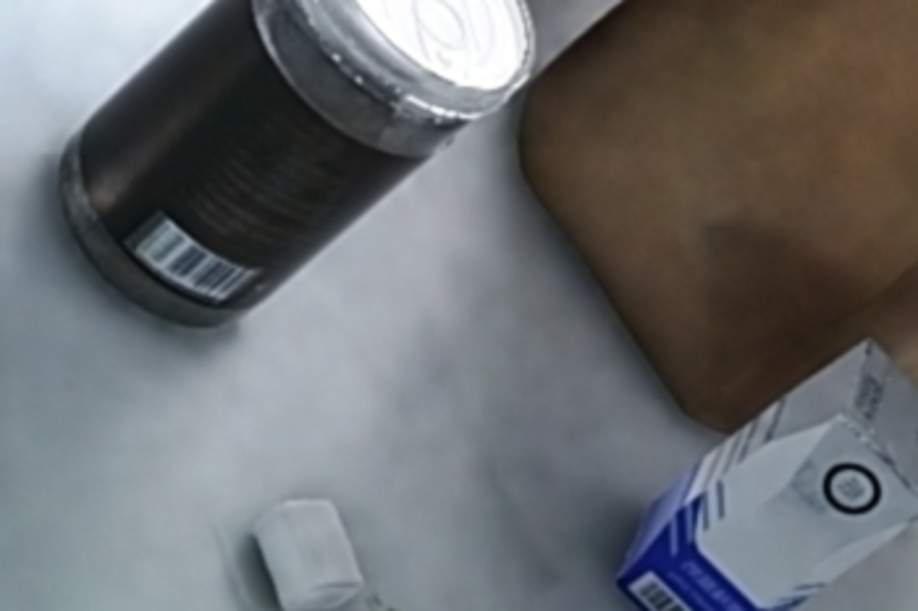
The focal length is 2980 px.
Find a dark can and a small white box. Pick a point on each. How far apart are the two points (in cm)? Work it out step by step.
Dark can: pixel (205, 135), depth ≈ 81.1 cm
Small white box: pixel (853, 413), depth ≈ 88.4 cm
Offset across the image ≈ 19.7 cm
Depth offset = 88.4 - 81.1 = 7.3 cm
Total distance = √(offset across the image² + depth offset²) = √(19.7² + 7.3²) = 21.0 cm
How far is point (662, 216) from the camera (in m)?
0.993
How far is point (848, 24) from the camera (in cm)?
94.8
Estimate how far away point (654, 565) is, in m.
0.915
